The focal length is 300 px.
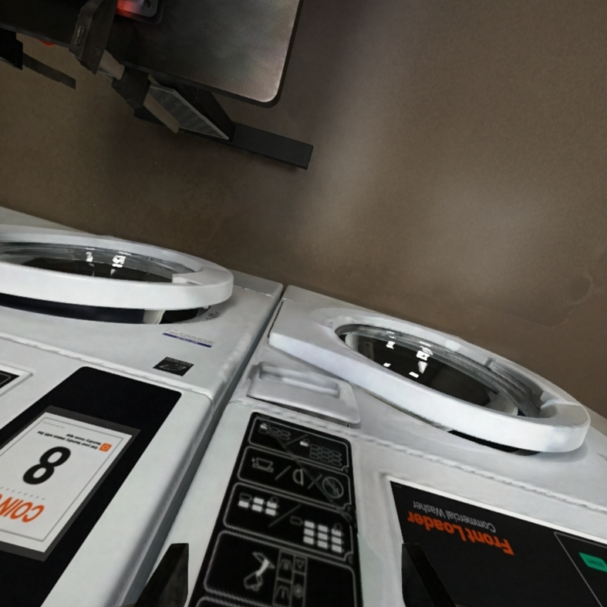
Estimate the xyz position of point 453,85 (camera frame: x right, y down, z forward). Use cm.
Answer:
(48.3, -70.6, 104.3)

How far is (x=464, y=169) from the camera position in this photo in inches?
43.02

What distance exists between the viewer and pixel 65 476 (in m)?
0.204

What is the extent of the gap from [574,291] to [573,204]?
313 mm

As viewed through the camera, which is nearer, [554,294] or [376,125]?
[376,125]

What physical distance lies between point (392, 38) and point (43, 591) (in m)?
1.389

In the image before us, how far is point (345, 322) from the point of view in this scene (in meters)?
0.727

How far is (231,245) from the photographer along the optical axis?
45.93 inches

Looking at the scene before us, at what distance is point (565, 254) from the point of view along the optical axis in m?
1.141

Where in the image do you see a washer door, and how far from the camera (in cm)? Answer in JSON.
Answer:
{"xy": [487, 392], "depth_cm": 65.9}

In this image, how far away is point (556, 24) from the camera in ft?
3.296

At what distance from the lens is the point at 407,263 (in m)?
1.162

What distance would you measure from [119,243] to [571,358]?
163.2cm

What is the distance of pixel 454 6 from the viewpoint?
100.1cm

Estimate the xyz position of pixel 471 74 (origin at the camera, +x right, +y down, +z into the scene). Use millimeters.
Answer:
(538, -733, 1036)

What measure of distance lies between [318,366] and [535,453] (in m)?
0.363

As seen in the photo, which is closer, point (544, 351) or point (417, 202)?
point (417, 202)

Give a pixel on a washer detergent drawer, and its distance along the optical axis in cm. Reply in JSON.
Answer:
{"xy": [272, 377], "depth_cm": 40.7}

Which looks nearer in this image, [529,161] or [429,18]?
[429,18]
